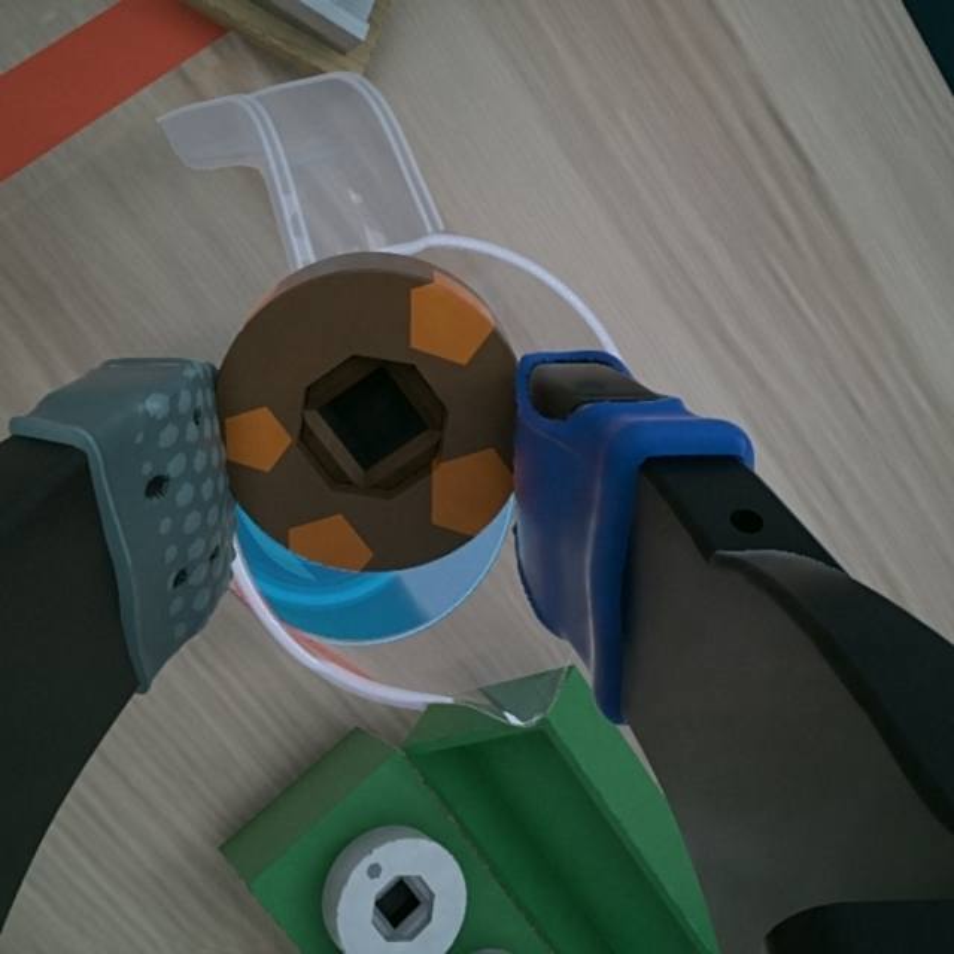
Is the white wheel seen at (359,910) positioned to the left or right of the gripper in this frame? Answer: Left.
